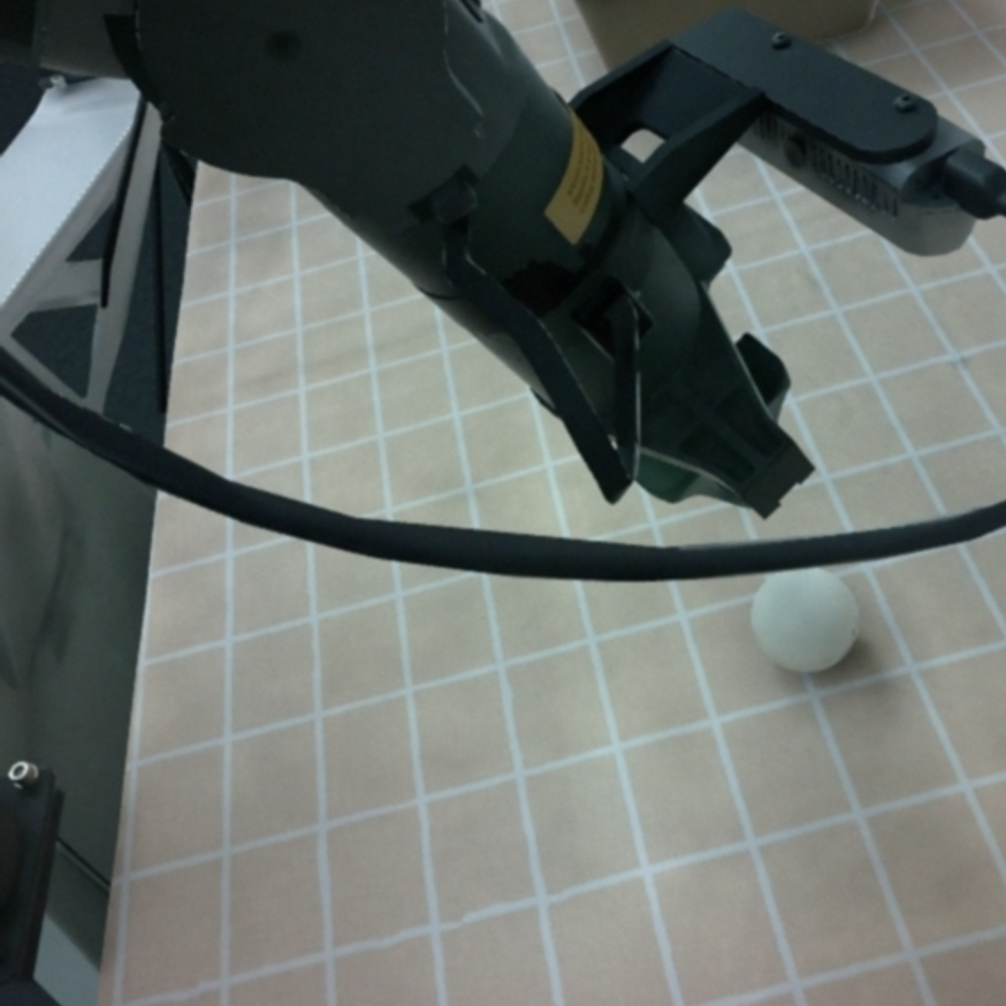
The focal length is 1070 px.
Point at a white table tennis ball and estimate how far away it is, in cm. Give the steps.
Position in the image: (807, 635)
Endpoints: (753, 626), (857, 614)
Size in pixels = √((857 - 753)² + (626 - 614)²) = 105 px
Physical size ≈ 3.9 cm
Distance from the camera = focal length × physical size / size in pixels = 1070 × 3.9 / 105 = 39.7 cm
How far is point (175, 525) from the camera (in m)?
0.53
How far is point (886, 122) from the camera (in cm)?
24.9
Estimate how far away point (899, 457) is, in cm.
47.3
